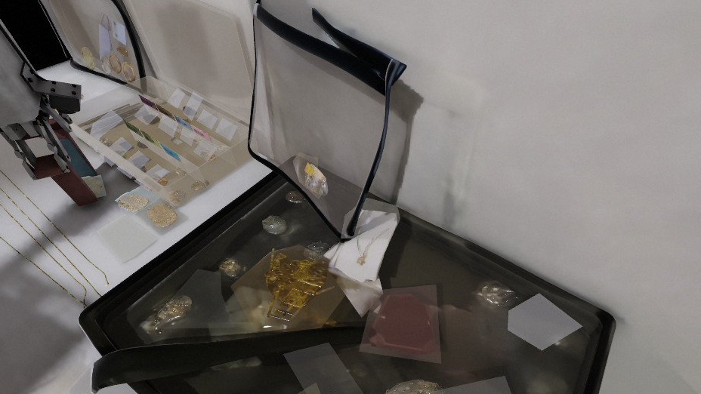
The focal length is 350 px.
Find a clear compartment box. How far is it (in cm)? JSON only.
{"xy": [155, 116], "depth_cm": 51.7}
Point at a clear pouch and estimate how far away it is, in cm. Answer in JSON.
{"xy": [298, 125], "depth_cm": 34.0}
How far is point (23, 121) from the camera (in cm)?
32.5
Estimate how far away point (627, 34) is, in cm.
19.6
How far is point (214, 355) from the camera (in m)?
0.278
